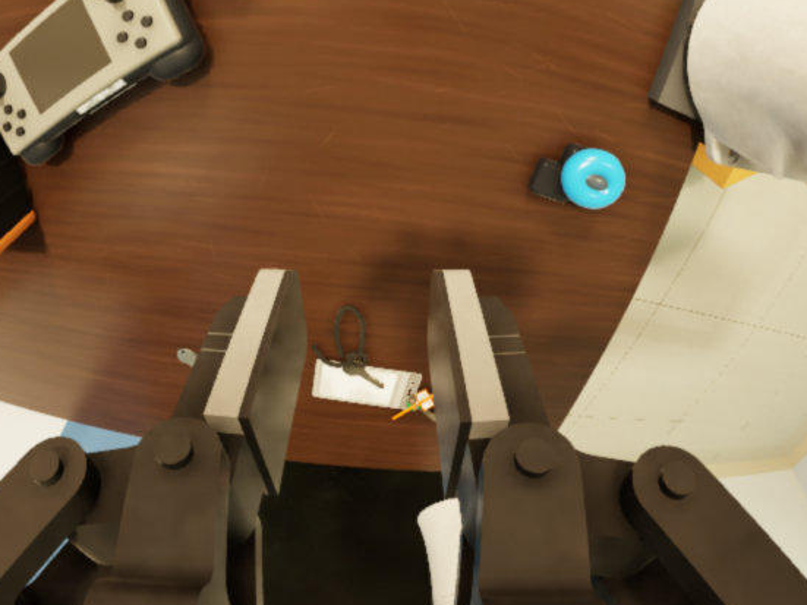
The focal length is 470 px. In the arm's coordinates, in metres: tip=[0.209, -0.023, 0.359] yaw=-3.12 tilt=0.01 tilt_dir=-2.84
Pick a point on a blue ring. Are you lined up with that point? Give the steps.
Blue ring: pixel (598, 177)
Where the gripper would land: (378, 67)
Gap right in the image ≈ 0.166 m
Gap up in the image ≈ -0.068 m
Image right, in the arm's axes = (cos(yaw), sin(yaw)) = (cos(-3.12), sin(-3.12)) = (-1.000, -0.022)
Image up, in the arm's axes = (-sin(yaw), cos(yaw)) = (0.022, -1.000)
Move = gap right × image right + gap up × image up = 0.166 × (-1.000, -0.022) + (-0.068) × (0.022, -1.000) = (-0.167, 0.064) m
Goal = tip + move = (0.209, -0.023) + (-0.167, 0.064) = (0.042, 0.041) m
Length of the move = √((-0.167)² + 0.064²) = 0.179 m
Lined up (within 0.02 m)? 0.179 ≥ 0.02, so no
